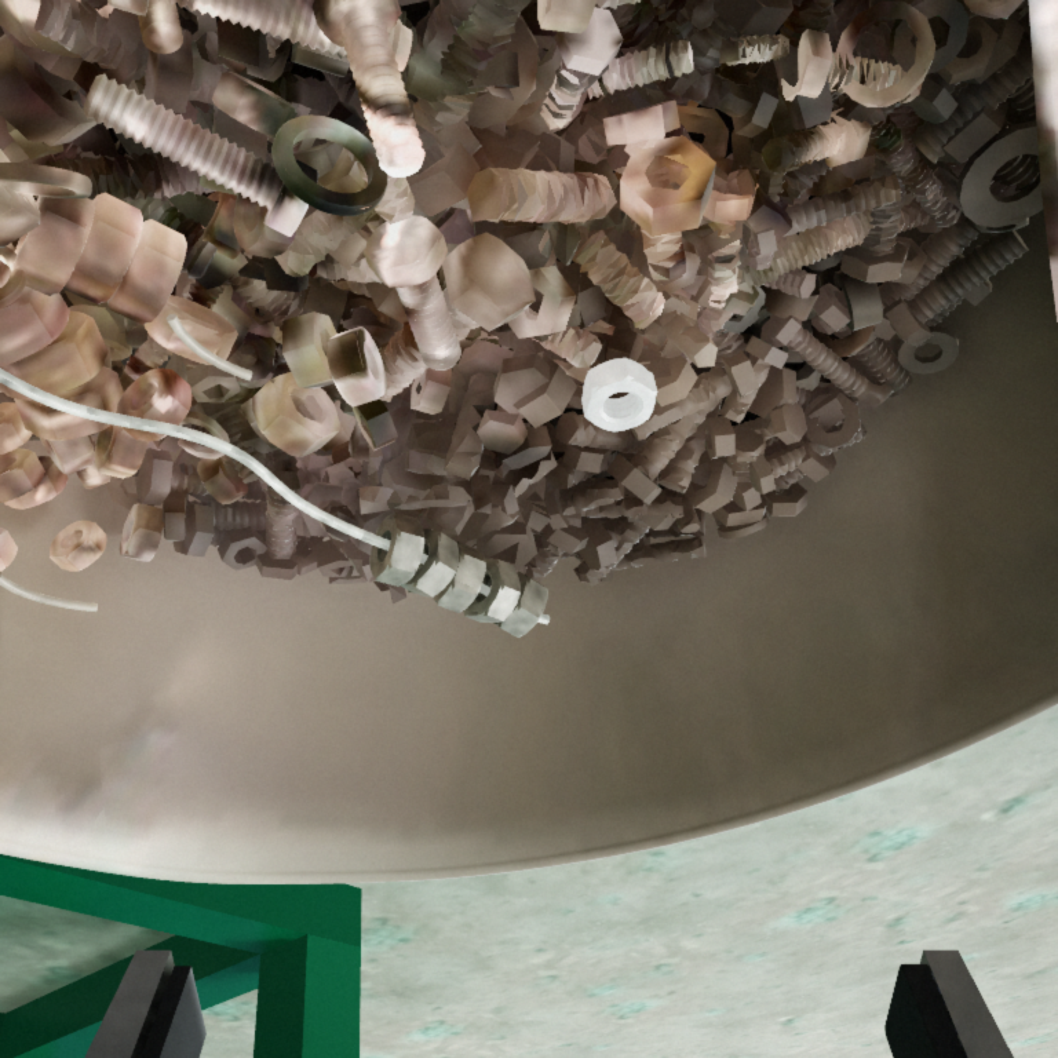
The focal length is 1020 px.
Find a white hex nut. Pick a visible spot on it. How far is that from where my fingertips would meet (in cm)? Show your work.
Where the fingertips would meet: pixel (547, 995), depth ≈ 12.1 cm
White hex nut: pixel (620, 368), depth ≈ 19.3 cm
Ahead = object depth - fingertip depth = 19.3 - 12.1 = 7.2 cm
Right of the fingertips ≈ 1.5 cm
Down from the fingertips ≈ -8.6 cm
Distance = sqrt(ahead^2 + right^2 + down^2) = sqrt(7.2^2 + 1.5^2 + (-8.6)^2) = 11.3 cm
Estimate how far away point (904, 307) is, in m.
0.23
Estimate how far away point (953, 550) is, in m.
0.26
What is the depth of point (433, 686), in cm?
29.4
